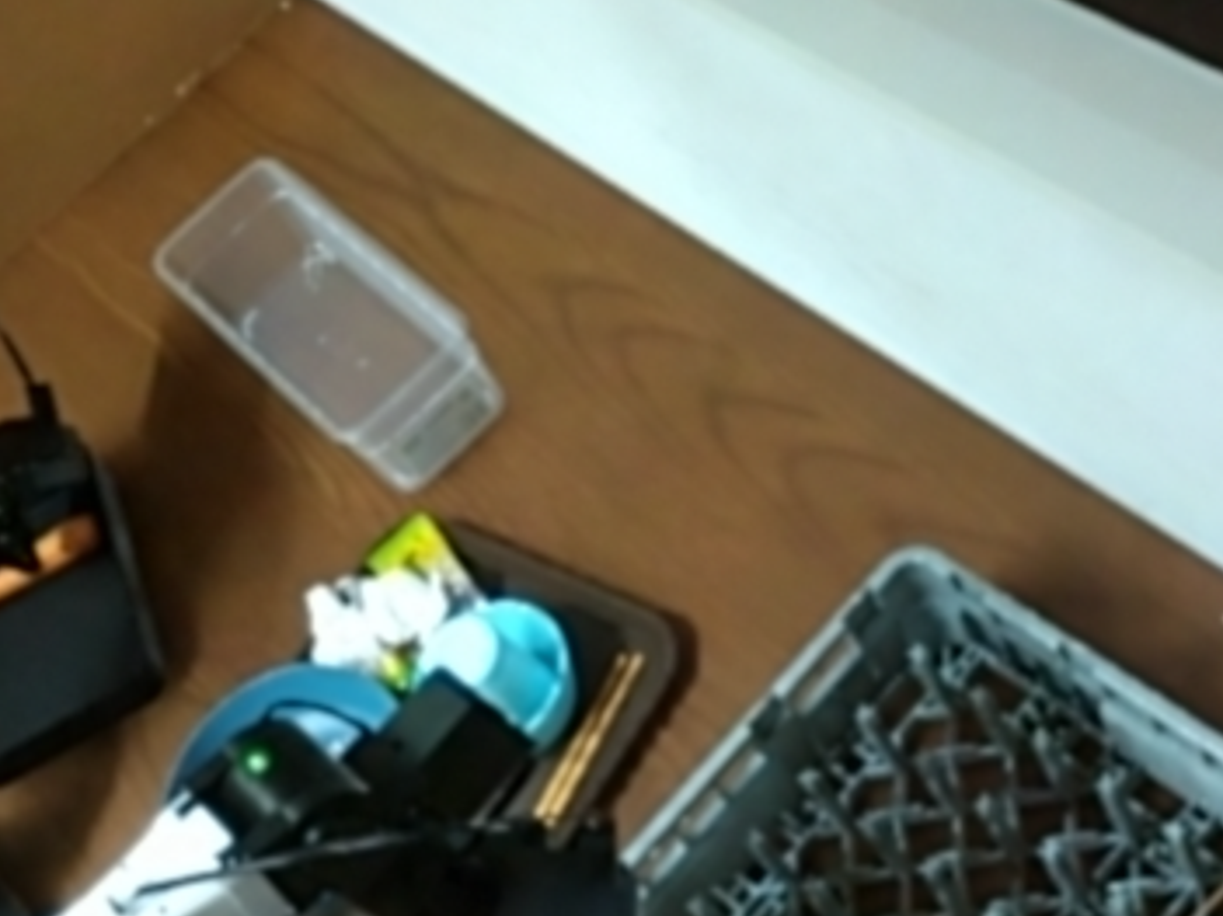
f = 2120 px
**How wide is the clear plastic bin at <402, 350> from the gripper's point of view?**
0.14 metres

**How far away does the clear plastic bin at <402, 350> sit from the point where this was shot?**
1.75 metres

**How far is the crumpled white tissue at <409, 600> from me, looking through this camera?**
1.57 metres

